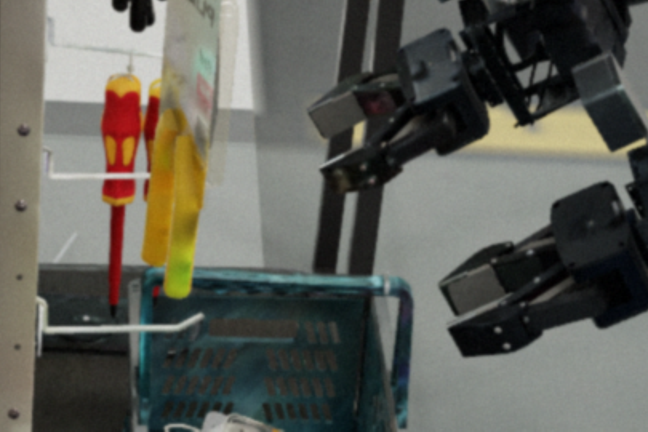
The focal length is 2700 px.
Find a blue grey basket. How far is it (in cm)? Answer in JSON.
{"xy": [255, 288], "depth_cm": 194.1}
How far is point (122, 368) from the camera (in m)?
2.260
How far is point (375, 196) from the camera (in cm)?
322.8
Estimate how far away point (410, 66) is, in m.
2.003
